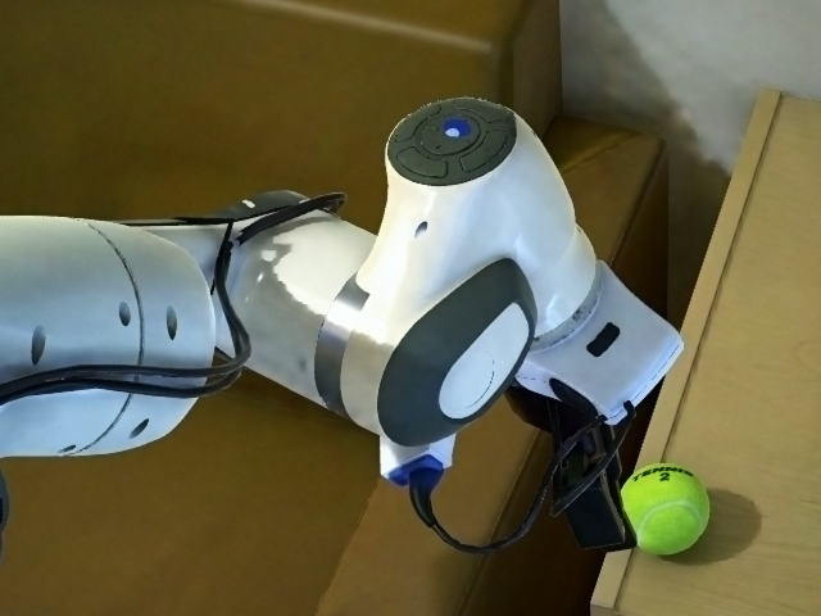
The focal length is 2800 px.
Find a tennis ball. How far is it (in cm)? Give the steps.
Location: (662, 521)
Opposite edges: (651, 464), (683, 549)
Size in the image = sqrt((683 - 651)^2 + (549 - 464)^2) = 91 px
Actual size: about 6.5 cm
Depth = focal length * actual size / size in the image = 2800 * 6.5 / 91 = 200.0 cm
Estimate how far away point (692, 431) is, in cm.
212.2
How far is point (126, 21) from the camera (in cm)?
234.4
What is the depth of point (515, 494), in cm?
215.2
